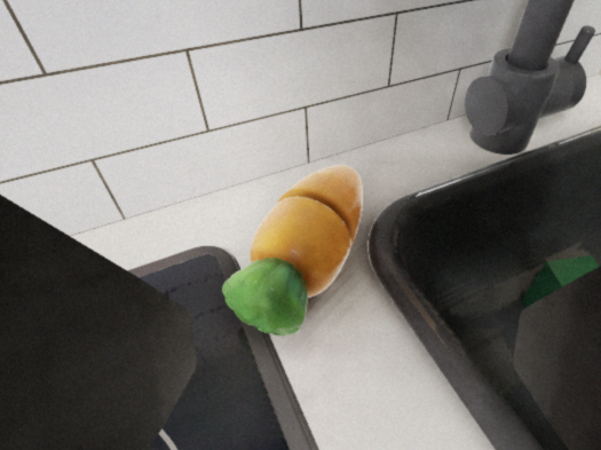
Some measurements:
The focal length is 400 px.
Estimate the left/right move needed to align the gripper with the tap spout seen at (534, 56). Right by 0.093 metres.
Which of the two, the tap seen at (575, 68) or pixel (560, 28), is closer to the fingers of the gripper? Pixel (560, 28).
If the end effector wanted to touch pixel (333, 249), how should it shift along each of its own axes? Left by 0.006 metres / down by 0.012 metres / forward by 0.076 metres.
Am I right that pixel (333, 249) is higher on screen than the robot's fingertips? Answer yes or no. Yes.
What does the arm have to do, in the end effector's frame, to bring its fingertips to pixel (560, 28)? Right by 0.102 metres / up by 0.074 metres / forward by 0.148 metres.
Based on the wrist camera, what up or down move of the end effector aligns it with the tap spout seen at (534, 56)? Up by 0.062 metres.
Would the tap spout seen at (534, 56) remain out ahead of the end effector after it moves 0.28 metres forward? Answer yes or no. No.
